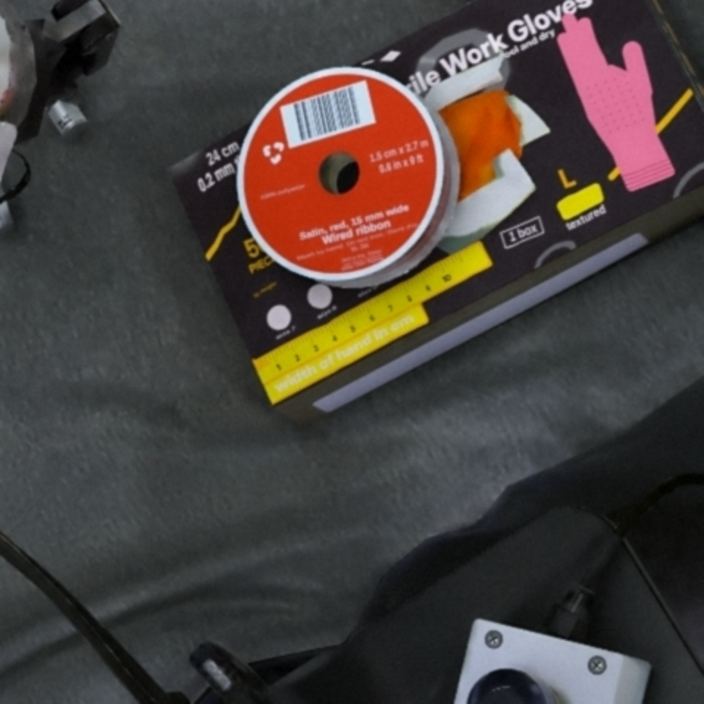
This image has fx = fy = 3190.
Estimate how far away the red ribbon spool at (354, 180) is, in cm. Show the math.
Real size ≈ 10.3 cm
Endpoints: (250, 128), (447, 227)
Apparent size = √((447 − 250)² + (227 − 128)²) = 220 px
Distance = focal length × real size / apparent size = 3190 × 10.3 / 220 = 149.3 cm
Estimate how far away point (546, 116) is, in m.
1.472
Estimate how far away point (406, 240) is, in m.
1.453
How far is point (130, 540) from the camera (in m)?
1.559
